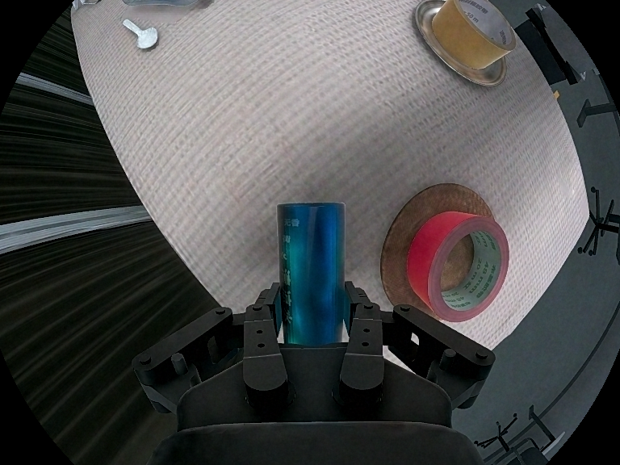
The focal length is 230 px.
Prompt: Depth reading at pixel (344,240), in m?
Response: Depth: 0.126m.

Prompt: Depth reading at pixel (398,324), in m?
Response: Depth: 0.098m.

Prompt: Depth reading at the yellow tape @ (474,39), in m?
Response: Depth: 0.128m.

Prompt: Depth reading at the blue bottle @ (313,274), in m?
Response: Depth: 0.116m.

